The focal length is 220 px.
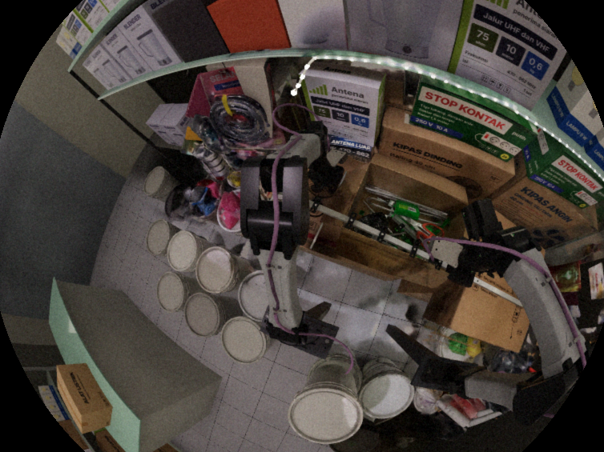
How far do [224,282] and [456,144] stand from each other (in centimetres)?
132.5

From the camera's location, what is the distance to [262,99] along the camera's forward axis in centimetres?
52.8

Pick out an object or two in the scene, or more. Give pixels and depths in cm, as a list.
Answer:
- brown fan box [463, 158]: 47.0 cm
- shelf box [191, 27]: 34.6 cm
- orange-red carton [266, 26]: 32.9 cm
- pail [158, 246]: 144.7 cm

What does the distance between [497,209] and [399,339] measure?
2.576 feet

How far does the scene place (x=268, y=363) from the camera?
138.6 cm

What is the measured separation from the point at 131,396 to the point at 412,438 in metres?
1.57

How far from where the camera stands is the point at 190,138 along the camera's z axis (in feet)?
3.33

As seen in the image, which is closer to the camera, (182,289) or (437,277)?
(437,277)

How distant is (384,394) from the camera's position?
878 millimetres

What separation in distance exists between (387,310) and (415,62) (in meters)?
1.43

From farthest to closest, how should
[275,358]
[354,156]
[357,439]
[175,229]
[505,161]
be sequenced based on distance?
[175,229], [275,358], [357,439], [354,156], [505,161]

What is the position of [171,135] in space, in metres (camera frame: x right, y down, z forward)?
(-0.843, -0.580, 1.138)

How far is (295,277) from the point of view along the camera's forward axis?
14.91 inches

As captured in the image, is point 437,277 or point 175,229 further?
point 175,229

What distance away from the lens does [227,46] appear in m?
0.41

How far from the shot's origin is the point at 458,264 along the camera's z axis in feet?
1.23

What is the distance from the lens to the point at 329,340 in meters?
0.51

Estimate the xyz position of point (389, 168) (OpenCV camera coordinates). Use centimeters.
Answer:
(25.3, -16.6, 57.8)
